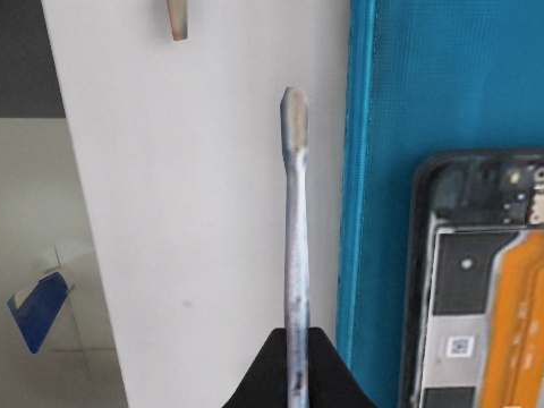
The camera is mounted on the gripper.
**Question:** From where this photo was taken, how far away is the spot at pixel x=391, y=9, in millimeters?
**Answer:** 110 mm

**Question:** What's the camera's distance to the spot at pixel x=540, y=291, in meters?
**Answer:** 0.137 m

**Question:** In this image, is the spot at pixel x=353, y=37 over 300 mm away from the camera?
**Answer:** No

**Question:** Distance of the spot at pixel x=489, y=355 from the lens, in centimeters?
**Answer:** 14.8 cm

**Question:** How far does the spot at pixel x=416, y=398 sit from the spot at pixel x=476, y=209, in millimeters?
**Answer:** 69 mm

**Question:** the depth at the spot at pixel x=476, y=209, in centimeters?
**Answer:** 12.3 cm

